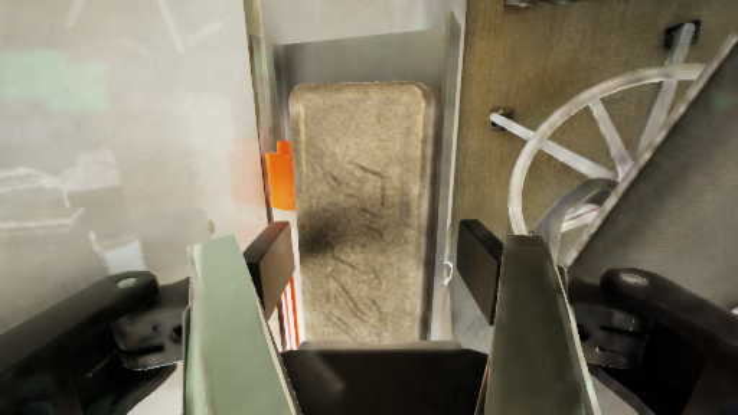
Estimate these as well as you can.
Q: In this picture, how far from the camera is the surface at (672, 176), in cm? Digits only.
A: 21
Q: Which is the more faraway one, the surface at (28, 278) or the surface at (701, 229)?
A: surface at (701, 229)
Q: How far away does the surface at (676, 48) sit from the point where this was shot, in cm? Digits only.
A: 65
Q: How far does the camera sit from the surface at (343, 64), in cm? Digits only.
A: 13
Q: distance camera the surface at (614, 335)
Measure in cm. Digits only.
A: 7
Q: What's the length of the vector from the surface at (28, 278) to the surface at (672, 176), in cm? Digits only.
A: 31
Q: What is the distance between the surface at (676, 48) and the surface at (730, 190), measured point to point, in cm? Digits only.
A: 70
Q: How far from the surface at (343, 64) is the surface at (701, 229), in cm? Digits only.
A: 26
